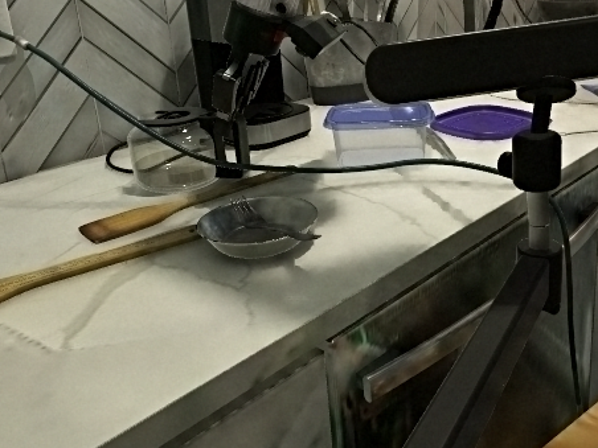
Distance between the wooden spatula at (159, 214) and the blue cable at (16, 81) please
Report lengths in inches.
About 11.7 in apart.
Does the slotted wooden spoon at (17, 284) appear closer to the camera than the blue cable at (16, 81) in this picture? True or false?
true
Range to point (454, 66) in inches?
Maybe 12.1 in.
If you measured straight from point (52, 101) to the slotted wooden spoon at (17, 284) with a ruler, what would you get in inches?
It's about 16.9 in.
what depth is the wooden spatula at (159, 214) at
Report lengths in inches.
Looks like 33.5 in.
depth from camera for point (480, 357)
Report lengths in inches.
The camera is 10.5 in from point (480, 357).
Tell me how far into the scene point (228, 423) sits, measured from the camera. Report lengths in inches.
The camera is 23.3 in from point (228, 423).
